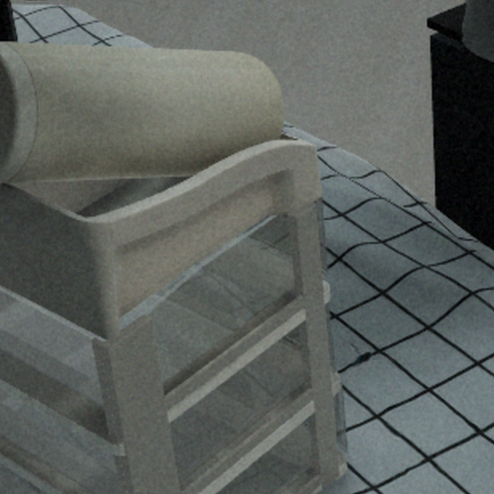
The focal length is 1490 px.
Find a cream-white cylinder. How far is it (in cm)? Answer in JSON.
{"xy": [115, 102], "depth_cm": 66.5}
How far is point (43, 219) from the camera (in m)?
0.654
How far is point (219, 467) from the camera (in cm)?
75.0
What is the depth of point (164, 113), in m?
0.686
